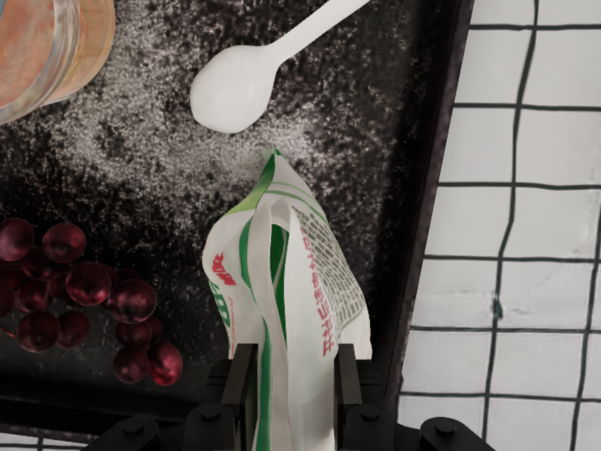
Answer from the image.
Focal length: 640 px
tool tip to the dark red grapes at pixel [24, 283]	160 millimetres.
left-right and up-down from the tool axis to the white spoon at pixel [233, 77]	Left 30 millimetres, up 87 millimetres.
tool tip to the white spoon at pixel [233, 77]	142 millimetres.
